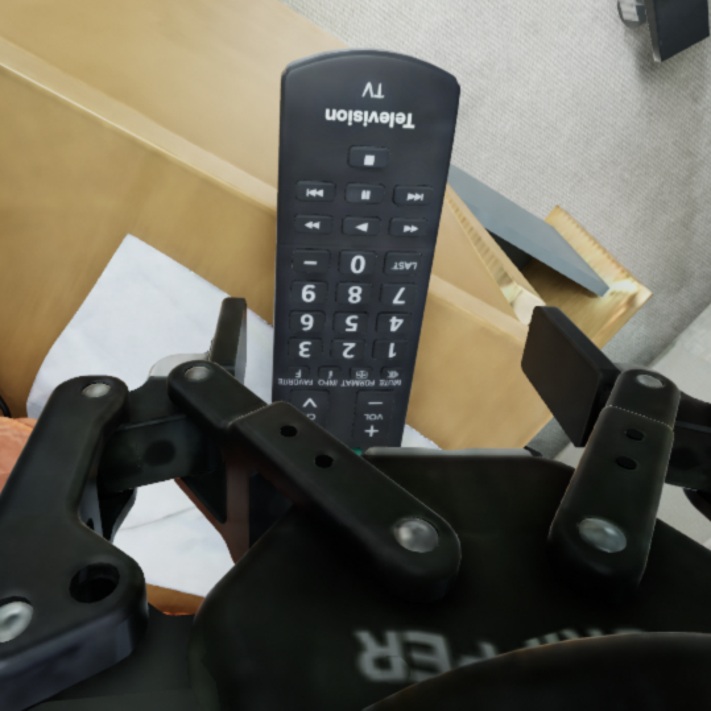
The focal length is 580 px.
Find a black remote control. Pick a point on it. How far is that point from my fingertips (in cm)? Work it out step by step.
Where the fingertips would meet: at (382, 313), depth ~ 17.7 cm
Black remote control: at (383, 201), depth ~ 16.7 cm
Forward = object depth - fingertip depth = 16.7 - 17.7 = -1.0 cm
Right of the fingertips ~ -0.1 cm
Down from the fingertips ~ -3.3 cm
Distance = sqrt(forward**2 + right**2 + down**2) = sqrt((-1.0)**2 + (-0.1)**2 + (-3.3)**2) = 3.4 cm
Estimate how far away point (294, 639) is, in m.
0.07
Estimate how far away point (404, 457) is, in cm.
10.1
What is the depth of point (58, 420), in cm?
10.1
